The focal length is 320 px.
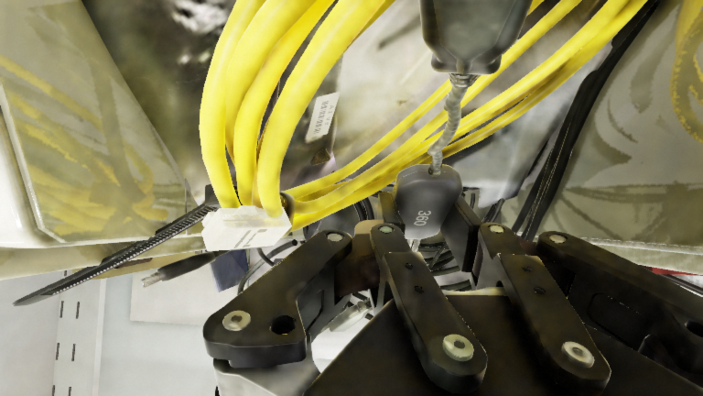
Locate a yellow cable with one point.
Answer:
(270,47)

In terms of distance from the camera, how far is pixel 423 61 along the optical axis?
154 millimetres

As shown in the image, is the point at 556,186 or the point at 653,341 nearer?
the point at 653,341

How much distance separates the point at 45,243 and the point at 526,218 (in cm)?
22.9

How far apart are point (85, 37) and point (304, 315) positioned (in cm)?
9.1

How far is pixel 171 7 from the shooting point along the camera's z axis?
8.6 cm

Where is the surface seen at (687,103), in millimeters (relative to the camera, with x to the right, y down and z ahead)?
(105, -30, 101)

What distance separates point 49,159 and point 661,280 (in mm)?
158

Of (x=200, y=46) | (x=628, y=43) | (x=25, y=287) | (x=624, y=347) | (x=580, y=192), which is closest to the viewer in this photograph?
(x=624, y=347)

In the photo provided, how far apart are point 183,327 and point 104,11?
0.295m

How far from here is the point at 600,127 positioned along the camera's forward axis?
0.141 m

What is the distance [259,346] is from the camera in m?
0.071

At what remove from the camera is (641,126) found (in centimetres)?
11.9

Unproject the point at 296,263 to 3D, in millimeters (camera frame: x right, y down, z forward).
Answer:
(-17, 20, 98)

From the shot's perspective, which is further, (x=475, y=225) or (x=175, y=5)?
(x=475, y=225)

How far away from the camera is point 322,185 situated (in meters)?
0.151

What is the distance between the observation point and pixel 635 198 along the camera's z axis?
12.2 centimetres

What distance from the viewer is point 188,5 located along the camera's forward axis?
8.6 cm
